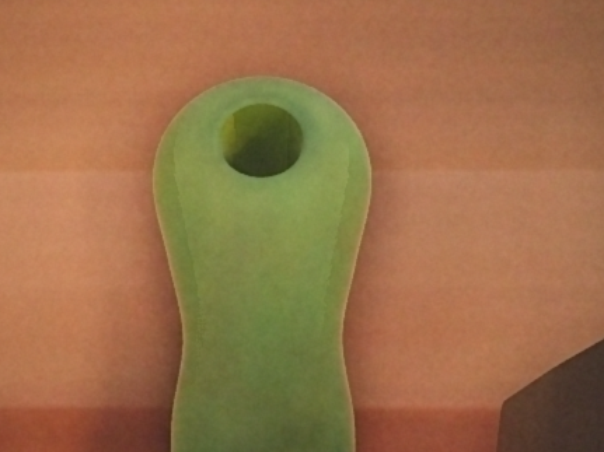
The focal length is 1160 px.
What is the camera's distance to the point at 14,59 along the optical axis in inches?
5.64

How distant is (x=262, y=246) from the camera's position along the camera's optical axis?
4.50 inches

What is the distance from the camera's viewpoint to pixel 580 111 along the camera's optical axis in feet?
0.47

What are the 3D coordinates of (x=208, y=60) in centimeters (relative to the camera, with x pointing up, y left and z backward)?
(2.1, 1.2, -14.4)

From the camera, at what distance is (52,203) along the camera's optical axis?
0.14 metres

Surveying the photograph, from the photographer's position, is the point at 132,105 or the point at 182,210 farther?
the point at 132,105

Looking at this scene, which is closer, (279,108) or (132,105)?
(279,108)

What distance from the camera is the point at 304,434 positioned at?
0.11 metres

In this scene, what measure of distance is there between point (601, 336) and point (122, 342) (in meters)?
0.05

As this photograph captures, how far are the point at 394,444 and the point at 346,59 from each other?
0.158ft

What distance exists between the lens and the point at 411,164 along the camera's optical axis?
0.14 metres

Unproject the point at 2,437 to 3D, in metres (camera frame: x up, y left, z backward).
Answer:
(-0.023, 0.032, -0.124)

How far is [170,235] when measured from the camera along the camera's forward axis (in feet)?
0.39

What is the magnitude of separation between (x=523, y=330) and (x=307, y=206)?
3.1 cm

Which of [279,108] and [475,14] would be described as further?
[475,14]

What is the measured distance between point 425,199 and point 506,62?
22 millimetres

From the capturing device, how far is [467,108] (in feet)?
0.47
